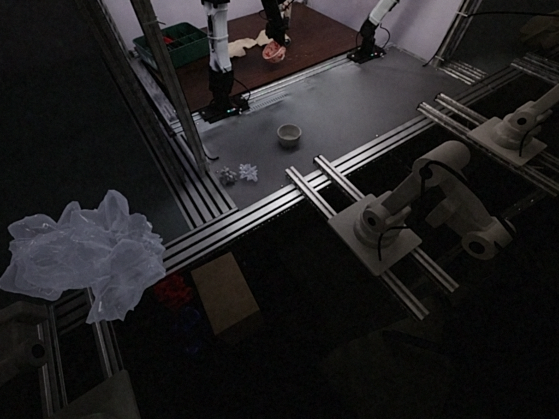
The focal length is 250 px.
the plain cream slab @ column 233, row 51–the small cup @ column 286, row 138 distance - 72.5 cm
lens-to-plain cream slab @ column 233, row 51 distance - 128.7 cm
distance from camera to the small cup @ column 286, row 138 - 91.5 cm
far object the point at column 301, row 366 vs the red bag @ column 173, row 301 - the point at column 301, row 366
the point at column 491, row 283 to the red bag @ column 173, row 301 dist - 106.8 cm
